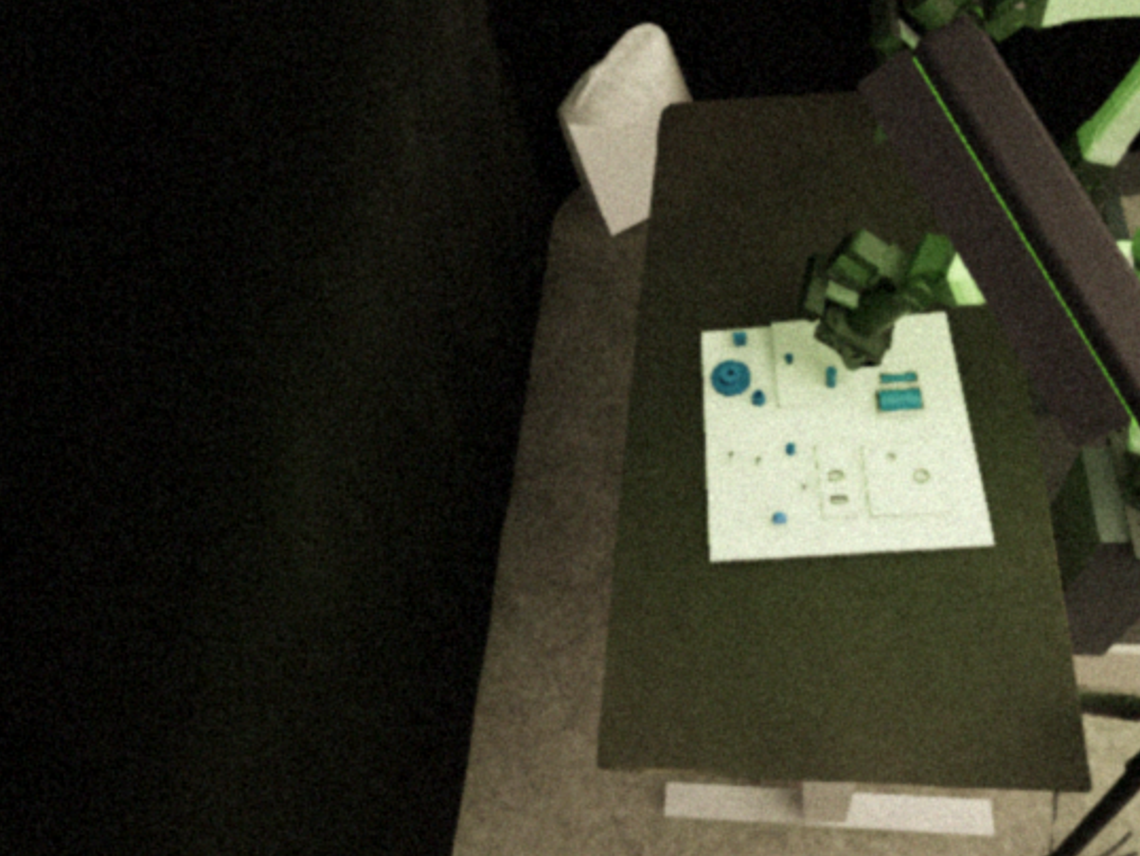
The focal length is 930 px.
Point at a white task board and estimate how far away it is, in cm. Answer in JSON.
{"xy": [886, 462], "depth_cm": 132.1}
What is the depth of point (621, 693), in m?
1.213
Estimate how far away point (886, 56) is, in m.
1.266
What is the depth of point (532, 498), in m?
2.334
